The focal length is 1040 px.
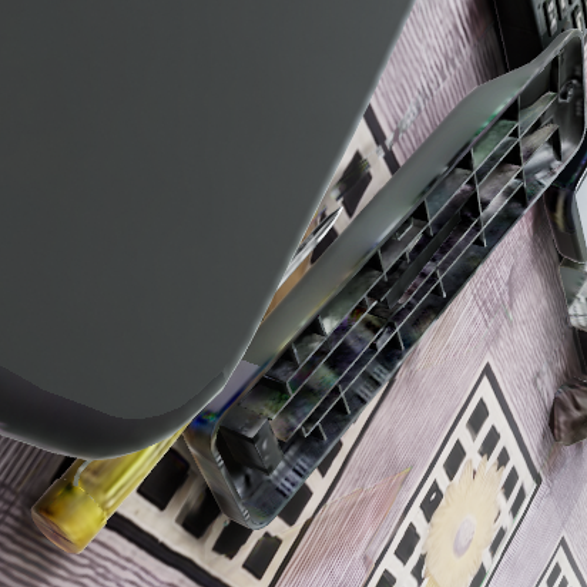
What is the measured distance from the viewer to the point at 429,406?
388 millimetres

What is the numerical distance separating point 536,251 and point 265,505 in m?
0.189

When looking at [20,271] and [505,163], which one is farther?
[505,163]

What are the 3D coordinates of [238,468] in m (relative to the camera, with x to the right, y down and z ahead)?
(-0.015, 0.049, 0.291)

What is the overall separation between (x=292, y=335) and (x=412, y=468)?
14.1 centimetres

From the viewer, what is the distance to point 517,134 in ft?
1.087

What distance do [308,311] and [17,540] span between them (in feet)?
0.306

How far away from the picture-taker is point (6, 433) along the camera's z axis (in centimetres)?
16.9

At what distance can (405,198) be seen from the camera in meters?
0.296

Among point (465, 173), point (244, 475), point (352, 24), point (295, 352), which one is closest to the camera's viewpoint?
point (352, 24)

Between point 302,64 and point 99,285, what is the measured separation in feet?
0.201

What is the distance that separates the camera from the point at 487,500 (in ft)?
1.517

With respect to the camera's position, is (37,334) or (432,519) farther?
(432,519)

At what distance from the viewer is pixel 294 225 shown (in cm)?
21.0

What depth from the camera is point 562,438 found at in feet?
1.604

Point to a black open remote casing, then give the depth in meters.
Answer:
(429, 252), 0.319 meters

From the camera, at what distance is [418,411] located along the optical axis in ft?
1.252

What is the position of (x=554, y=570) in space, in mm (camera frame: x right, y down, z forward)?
(143, 151, 567)
